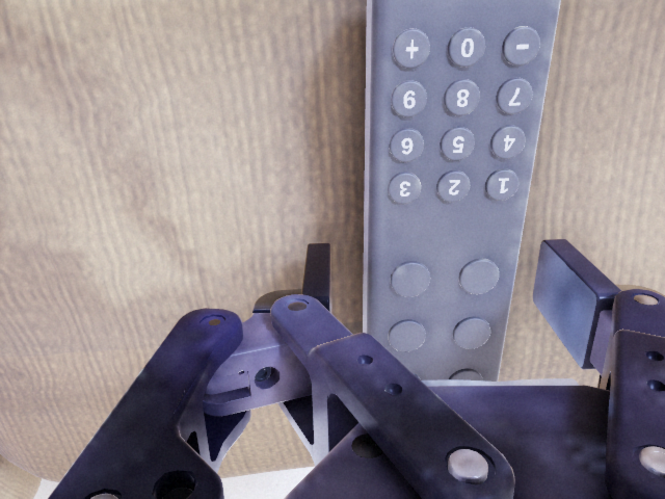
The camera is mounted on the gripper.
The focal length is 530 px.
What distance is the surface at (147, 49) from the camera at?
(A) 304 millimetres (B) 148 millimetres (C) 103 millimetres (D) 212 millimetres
B

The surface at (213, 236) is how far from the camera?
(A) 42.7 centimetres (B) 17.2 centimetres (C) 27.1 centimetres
B

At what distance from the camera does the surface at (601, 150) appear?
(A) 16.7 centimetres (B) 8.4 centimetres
A

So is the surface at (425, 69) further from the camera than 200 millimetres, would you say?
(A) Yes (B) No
B

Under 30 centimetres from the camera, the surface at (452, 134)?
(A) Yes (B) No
A

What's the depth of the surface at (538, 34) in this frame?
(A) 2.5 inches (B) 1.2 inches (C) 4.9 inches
C

